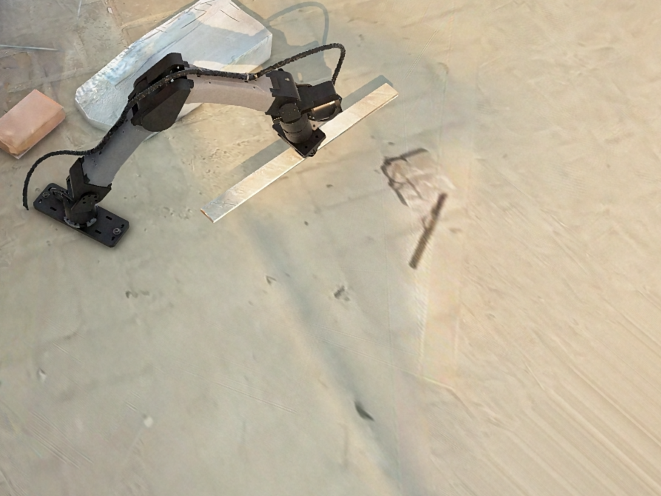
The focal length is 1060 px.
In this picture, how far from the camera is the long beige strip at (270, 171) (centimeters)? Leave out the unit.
222
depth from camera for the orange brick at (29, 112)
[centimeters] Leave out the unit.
228
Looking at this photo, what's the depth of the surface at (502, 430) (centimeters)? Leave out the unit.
206
